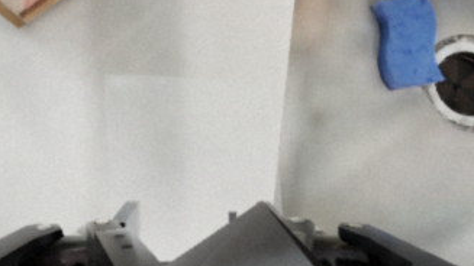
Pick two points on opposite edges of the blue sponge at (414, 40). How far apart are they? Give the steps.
Actual size ≈ 7.1 cm
Endpoints: (379, 46), (436, 37)
Size in the image = √((436 − 379)² + (46 − 37)²) = 58 px
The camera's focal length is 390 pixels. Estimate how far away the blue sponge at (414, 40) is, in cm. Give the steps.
Distance = focal length × actual size / size in the image = 390 × 7.1 / 58 = 47.7 cm
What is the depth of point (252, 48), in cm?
34.4
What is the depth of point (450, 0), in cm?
52.8
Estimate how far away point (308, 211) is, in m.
0.480
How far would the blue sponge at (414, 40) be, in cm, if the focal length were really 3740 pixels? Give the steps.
Distance = focal length × actual size / size in the image = 3740 × 7.1 / 58 = 457.8 cm
